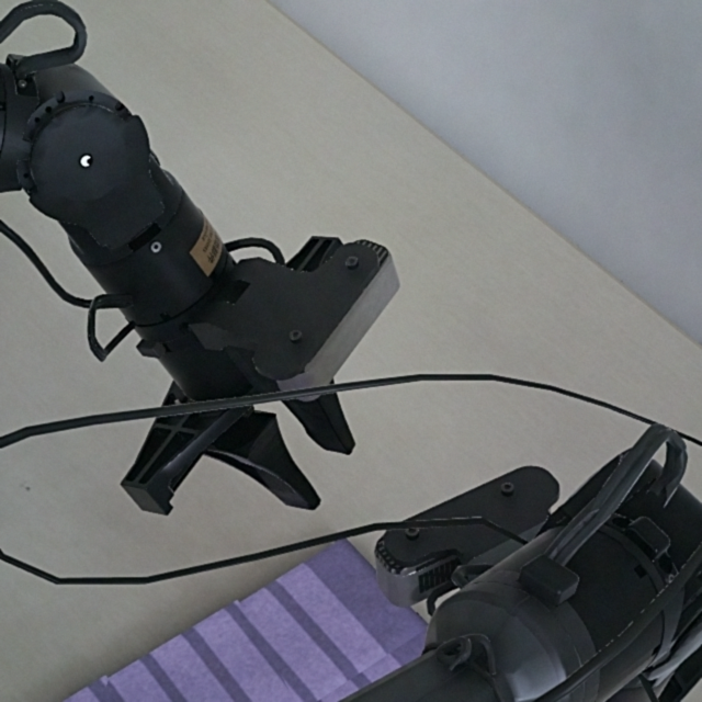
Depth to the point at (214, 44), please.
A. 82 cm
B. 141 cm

B. 141 cm

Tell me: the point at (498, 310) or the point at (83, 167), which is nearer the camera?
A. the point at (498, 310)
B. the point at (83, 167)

B. the point at (83, 167)

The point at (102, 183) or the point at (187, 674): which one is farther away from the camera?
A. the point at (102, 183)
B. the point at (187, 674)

B. the point at (187, 674)

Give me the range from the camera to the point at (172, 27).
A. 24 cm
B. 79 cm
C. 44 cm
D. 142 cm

D. 142 cm

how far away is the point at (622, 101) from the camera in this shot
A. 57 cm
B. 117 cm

B. 117 cm

